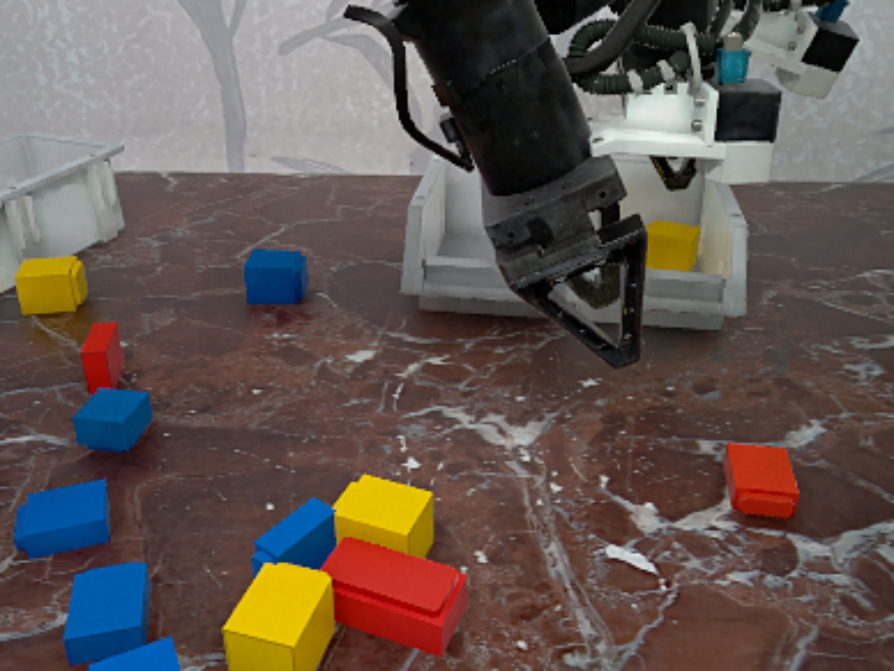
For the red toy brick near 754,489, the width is 35mm.
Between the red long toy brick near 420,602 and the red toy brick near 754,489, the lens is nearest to the red long toy brick.
